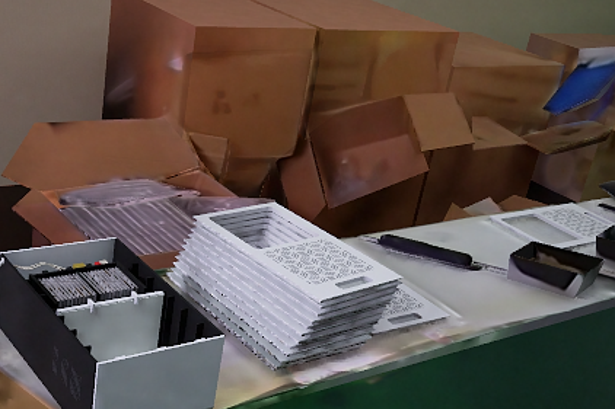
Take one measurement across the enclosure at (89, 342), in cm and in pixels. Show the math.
Actual size ≈ 23.9 cm
Endpoints: (41, 380), (167, 283)
Apparent size = √((167 - 41)² + (380 - 283)²) = 159 px
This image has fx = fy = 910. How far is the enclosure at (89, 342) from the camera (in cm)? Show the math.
Distance from the camera = focal length · actual size / apparent size = 910 · 23.9 / 159 = 136.8 cm
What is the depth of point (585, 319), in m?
1.867
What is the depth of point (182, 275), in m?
1.653
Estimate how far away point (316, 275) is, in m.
1.505
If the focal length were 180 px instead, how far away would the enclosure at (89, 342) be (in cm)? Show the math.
Distance from the camera = focal length · actual size / apparent size = 180 · 23.9 / 159 = 27.1 cm
